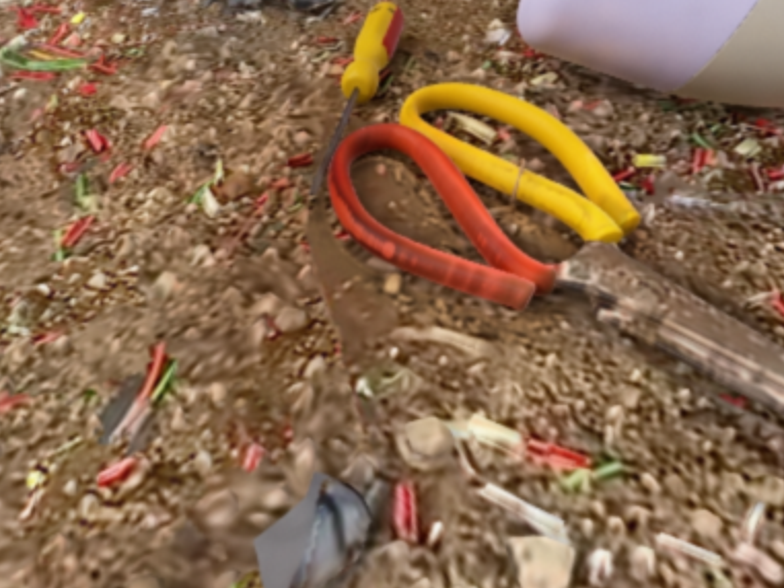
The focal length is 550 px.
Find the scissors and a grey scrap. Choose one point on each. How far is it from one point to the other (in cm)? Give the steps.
Scissors: at (684, 321), depth ~ 16.6 cm
Grey scrap: at (311, 537), depth ~ 14.1 cm
Gap in the image plane ~ 12.6 cm
Depth gap = 16.6 - 14.1 = 2.5 cm
Straight-line distance = sqrt(gap in the image plane**2 + depth gap**2) = sqrt(12.6**2 + 2.5**2) = 12.8 cm
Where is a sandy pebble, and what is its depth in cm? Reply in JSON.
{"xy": [422, 443], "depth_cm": 15.3}
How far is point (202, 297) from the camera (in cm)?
19.0
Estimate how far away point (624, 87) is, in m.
0.239
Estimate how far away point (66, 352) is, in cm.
18.1
